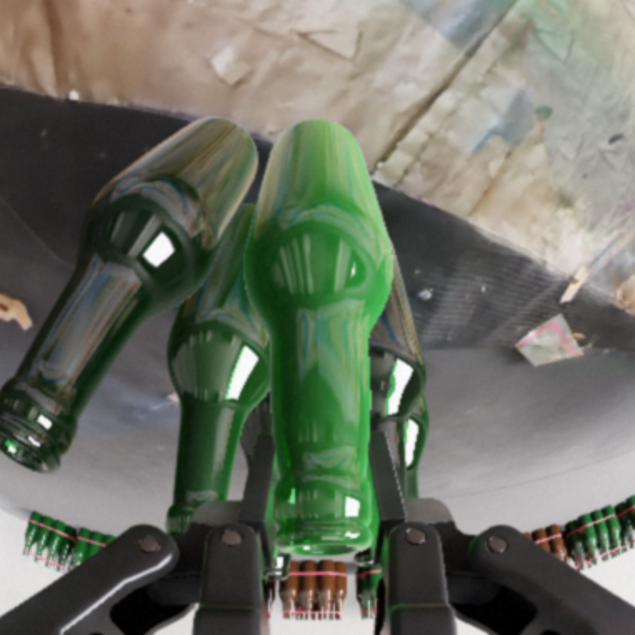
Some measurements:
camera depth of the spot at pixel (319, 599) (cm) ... 124.8
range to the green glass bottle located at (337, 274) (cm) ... 13.7
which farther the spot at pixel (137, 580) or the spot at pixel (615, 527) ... spot at pixel (615, 527)
